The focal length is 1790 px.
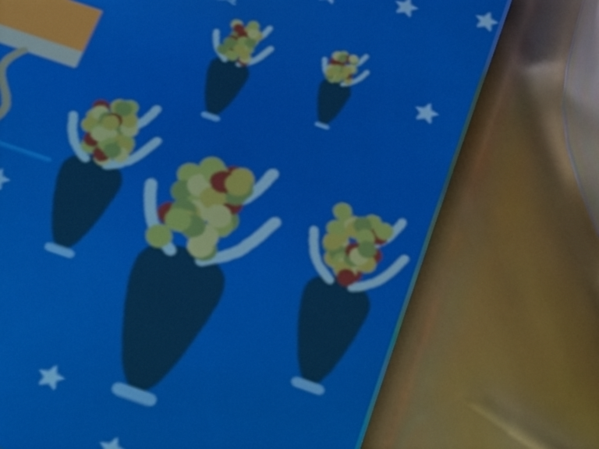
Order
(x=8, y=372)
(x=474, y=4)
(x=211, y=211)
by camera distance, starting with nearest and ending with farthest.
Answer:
1. (x=8, y=372)
2. (x=211, y=211)
3. (x=474, y=4)

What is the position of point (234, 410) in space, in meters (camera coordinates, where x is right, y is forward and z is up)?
(-0.016, 0.426, -0.044)

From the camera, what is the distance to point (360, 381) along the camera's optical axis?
435mm

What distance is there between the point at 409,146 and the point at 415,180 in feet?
0.033

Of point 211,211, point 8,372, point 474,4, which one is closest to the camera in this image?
point 8,372

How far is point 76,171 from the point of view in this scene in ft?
1.476

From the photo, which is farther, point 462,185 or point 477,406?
point 462,185

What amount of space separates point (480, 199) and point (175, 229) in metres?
0.085

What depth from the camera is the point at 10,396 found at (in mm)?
420

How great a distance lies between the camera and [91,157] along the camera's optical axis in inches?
17.81

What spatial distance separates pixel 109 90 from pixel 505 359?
4.85 inches

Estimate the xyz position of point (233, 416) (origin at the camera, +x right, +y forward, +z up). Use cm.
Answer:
(-1.6, 42.6, -4.6)

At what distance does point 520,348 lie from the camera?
458 mm

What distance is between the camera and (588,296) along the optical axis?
0.468 m

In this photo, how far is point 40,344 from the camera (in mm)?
427

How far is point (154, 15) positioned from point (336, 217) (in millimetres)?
75

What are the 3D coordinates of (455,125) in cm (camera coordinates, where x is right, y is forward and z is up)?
(4.1, 47.3, 2.6)

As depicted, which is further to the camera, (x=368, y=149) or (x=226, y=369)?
(x=368, y=149)

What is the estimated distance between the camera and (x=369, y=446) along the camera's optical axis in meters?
0.439

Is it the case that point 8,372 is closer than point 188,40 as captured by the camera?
Yes

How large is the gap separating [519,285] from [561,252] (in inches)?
0.63

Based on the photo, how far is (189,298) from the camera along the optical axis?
1.438 ft
